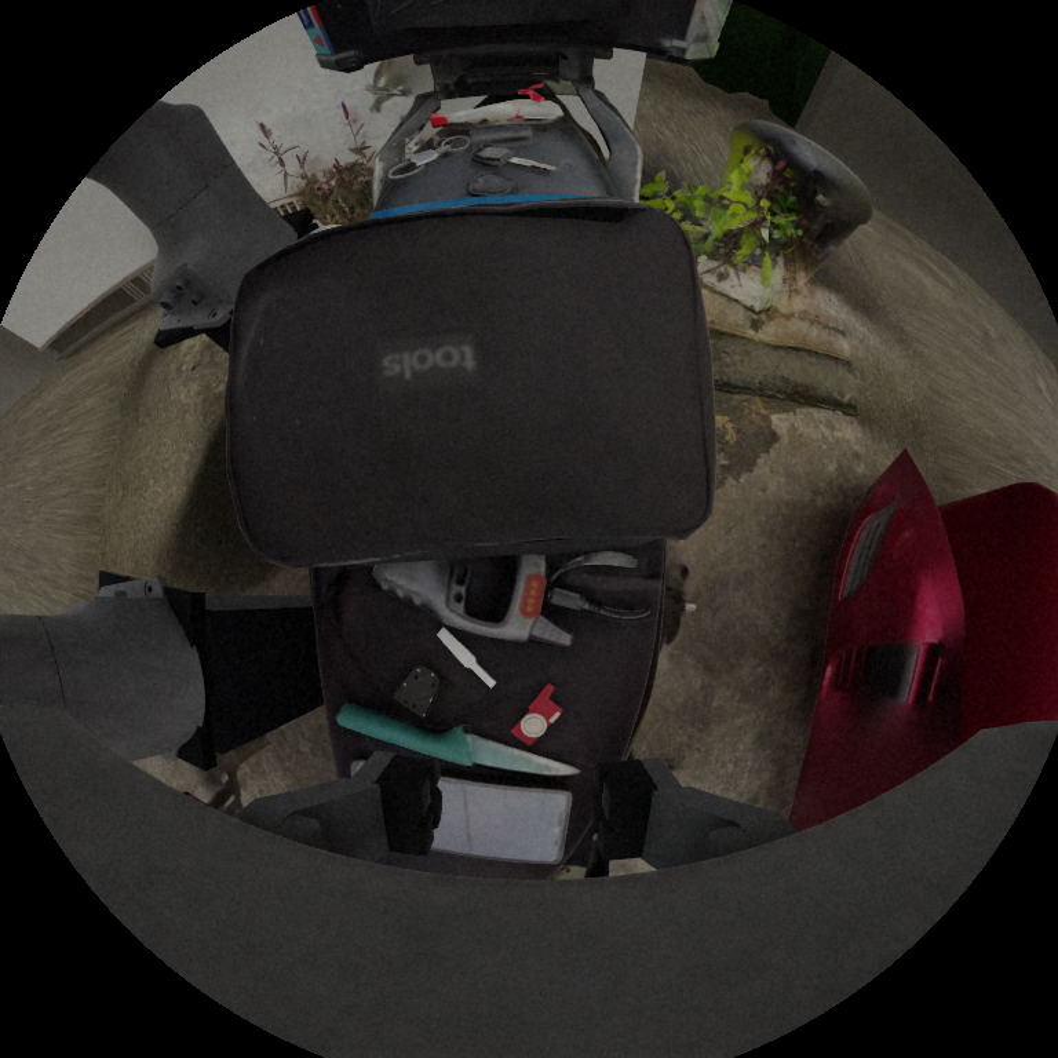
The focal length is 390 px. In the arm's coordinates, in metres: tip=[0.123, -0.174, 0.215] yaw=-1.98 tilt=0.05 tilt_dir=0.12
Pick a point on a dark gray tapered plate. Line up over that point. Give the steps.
Dark gray tapered plate: at (413, 701)
Where the gripper would land: (528, 655)
Offset right in the picture ≈ -0.080 m
Offset up in the picture ≈ -0.038 m
Picture right, in the arm's axes = (cos(yaw), sin(yaw)) = (cos(-1.98), sin(-1.98)) = (-0.398, -0.917)
Picture up, in the arm's axes = (-sin(yaw), cos(yaw)) = (0.917, -0.398)
Move = offset right × picture right + offset up × picture up = -0.080 × (-0.398, -0.917) + (-0.038) × (0.917, -0.398) = (-0.003, 0.088) m
New position = tip + move = (0.123, -0.174) + (-0.003, 0.088) = (0.120, -0.086) m
Distance to move = √((-0.003)² + 0.088²) = 0.088 m
Already lined up (within 0.02 m)? 0.088 ≥ 0.02, so no
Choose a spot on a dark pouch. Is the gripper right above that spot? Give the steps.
Dark pouch: at (548, 340)
Where the gripper would land: (528, 655)
Offset right in the picture ≈ 0.007 m
Offset up in the picture ≈ 0.132 m
Picture right, in the arm's axes = (cos(yaw), sin(yaw)) = (cos(-1.98), sin(-1.98)) = (-0.398, -0.917)
Picture up, in the arm's axes = (-sin(yaw), cos(yaw)) = (0.917, -0.398)
Move = offset right × picture right + offset up × picture up = 0.007 × (-0.398, -0.917) + 0.132 × (0.917, -0.398) = (0.118, -0.059) m
New position = tip + move = (0.123, -0.174) + (0.118, -0.059) = (0.241, -0.233) m
Distance to move = √(0.118² + (-0.059)²) = 0.132 m
Lined up (within 0.02 m)? 0.132 ≥ 0.02, so no
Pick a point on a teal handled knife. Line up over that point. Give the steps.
Teal handled knife: at (368, 721)
Where the gripper would land: (528, 655)
Offset right in the picture ≈ -0.113 m
Offset up in the picture ≈ -0.054 m
Picture right, in the arm's axes = (cos(yaw), sin(yaw)) = (cos(-1.98), sin(-1.98)) = (-0.398, -0.917)
Picture up, in the arm's axes = (-sin(yaw), cos(yaw)) = (0.917, -0.398)
Move = offset right × picture right + offset up × picture up = -0.113 × (-0.398, -0.917) + (-0.054) × (0.917, -0.398) = (-0.005, 0.125) m
New position = tip + move = (0.123, -0.174) + (-0.005, 0.125) = (0.118, -0.049) m
Distance to move = √((-0.005)² + 0.125²) = 0.125 m
Already lined up (within 0.02 m)? 0.125 ≥ 0.02, so no
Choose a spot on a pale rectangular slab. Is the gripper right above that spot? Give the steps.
Pale rectangular slab: at (529, 834)
Where the gripper would land: (528, 655)
Offset right in the picture ≈ 0.003 m
Offset up in the picture ≈ -0.142 m
Picture right, in the arm's axes = (cos(yaw), sin(yaw)) = (cos(-1.98), sin(-1.98)) = (-0.398, -0.917)
Picture up, in the arm's axes = (-sin(yaw), cos(yaw)) = (0.917, -0.398)
Move = offset right × picture right + offset up × picture up = 0.003 × (-0.398, -0.917) + (-0.142) × (0.917, -0.398) = (-0.131, 0.054) m
New position = tip + move = (0.123, -0.174) + (-0.131, 0.054) = (-0.008, -0.120) m
Distance to move = √((-0.131)² + 0.054²) = 0.142 m
Lined up (within 0.02 m)? 0.142 ≥ 0.02, so no
